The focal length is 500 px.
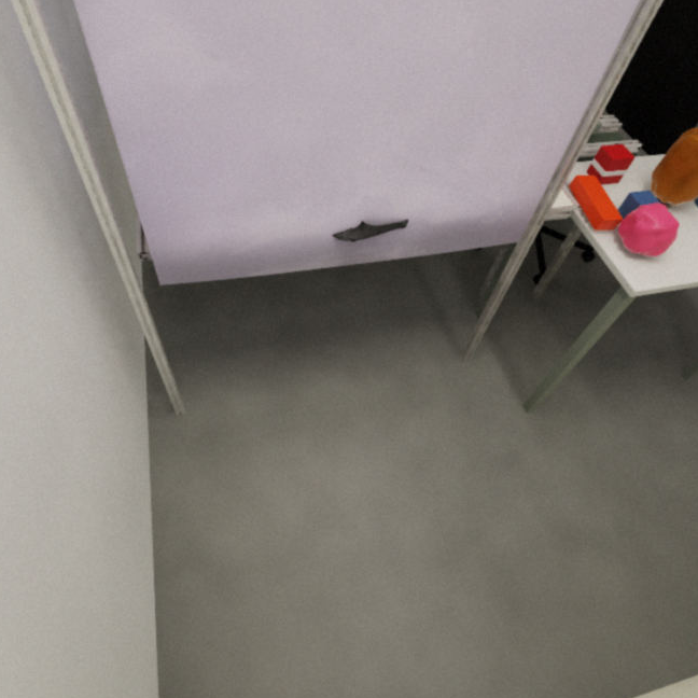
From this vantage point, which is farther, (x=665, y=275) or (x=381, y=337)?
(x=381, y=337)

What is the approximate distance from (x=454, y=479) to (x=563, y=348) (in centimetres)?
81.9

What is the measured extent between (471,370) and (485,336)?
195 millimetres

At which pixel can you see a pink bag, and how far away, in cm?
(651,229), 130.3 cm

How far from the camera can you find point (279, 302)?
6.999 ft

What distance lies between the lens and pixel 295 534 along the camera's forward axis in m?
1.602

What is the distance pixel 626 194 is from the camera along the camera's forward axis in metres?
1.558

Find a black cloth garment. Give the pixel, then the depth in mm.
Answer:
[361,234], 1294 mm

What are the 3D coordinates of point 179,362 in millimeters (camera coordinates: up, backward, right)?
(-52, -1914, -661)

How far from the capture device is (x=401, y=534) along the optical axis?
1.638 metres

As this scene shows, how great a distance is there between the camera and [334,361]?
199.1cm

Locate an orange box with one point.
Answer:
[603,207]

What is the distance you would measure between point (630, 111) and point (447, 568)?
1.953 meters

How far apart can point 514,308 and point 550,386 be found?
570 millimetres

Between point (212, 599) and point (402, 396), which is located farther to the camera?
point (402, 396)

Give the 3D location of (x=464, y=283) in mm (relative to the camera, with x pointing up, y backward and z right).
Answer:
(303, -2307, 536)

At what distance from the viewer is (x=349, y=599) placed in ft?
4.968

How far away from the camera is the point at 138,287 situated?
4.019 ft

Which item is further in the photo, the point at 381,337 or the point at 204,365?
the point at 381,337

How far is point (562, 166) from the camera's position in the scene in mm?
1296
